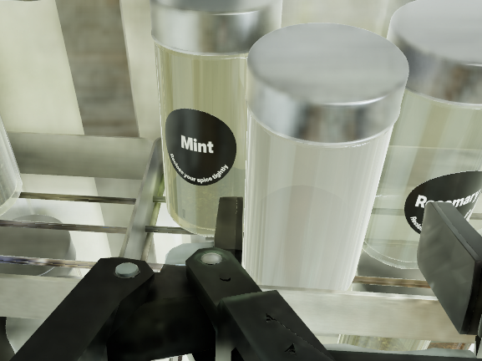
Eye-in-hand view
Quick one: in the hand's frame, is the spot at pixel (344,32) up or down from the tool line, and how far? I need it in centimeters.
The gripper should go 5.5 centimeters up.
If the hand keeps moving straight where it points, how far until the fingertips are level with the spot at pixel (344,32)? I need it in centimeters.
Roughly 1.5 centimeters.
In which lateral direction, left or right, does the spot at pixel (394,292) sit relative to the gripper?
Confirmed: right.
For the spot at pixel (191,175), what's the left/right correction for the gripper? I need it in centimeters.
4.5 centimeters to the left, approximately.
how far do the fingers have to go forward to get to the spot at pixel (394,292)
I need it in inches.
Something like 2.2 inches.
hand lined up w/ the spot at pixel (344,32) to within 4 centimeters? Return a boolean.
False
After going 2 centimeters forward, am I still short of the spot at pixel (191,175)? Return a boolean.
True
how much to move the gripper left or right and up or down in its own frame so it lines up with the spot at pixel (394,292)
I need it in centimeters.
It's 4.3 centimeters to the right and 6.2 centimeters down in the gripper's frame.
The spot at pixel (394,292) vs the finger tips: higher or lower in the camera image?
The spot at pixel (394,292) is lower in the camera image.
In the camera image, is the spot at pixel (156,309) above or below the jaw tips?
The spot at pixel (156,309) appears below the jaw tips in the camera image.
